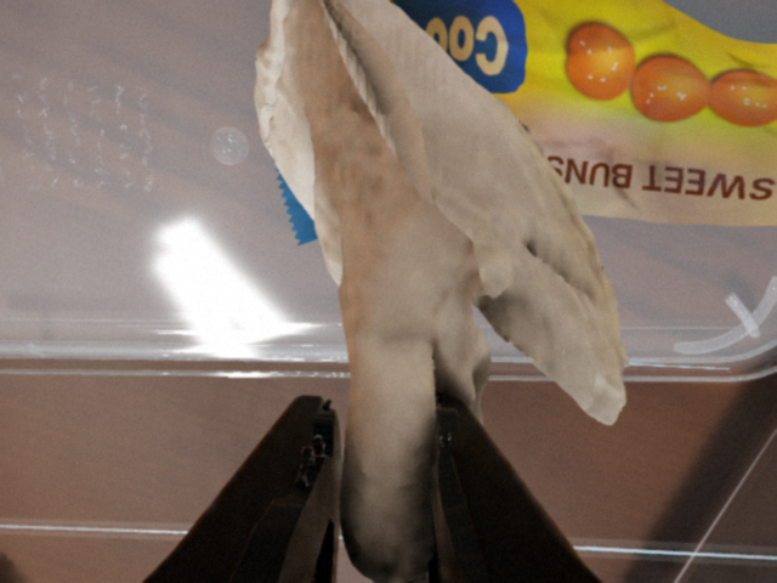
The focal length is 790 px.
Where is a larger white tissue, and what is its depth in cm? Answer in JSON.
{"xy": [413, 197], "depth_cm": 8.4}
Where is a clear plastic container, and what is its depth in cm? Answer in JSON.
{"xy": [194, 352], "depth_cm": 20.5}
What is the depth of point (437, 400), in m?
0.08
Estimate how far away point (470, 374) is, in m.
0.08
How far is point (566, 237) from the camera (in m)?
0.10
